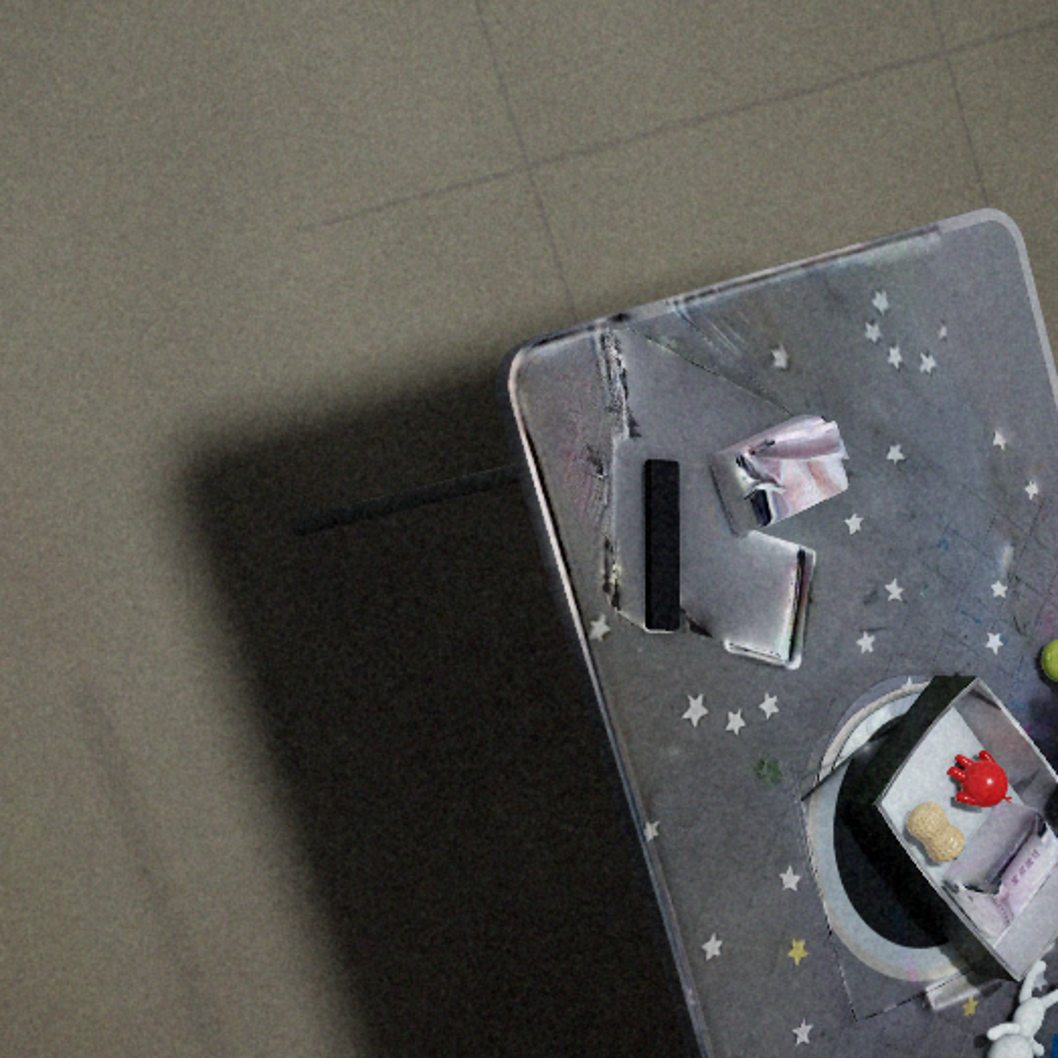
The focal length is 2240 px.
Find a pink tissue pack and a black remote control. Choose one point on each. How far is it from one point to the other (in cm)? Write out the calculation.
Pink tissue pack: at (789, 450), depth ≈ 221.8 cm
Black remote control: at (656, 577), depth ≈ 218.2 cm
Difference across the image ≈ 18.1 cm
Depth difference = 221.8 - 218.2 = 3.6 cm
Total distance = √(difference across the image² + depth difference²) = √(18.1² + 3.6²) = 18.5 cm
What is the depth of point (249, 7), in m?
2.741
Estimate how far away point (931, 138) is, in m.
3.434
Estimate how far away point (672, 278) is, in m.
3.122
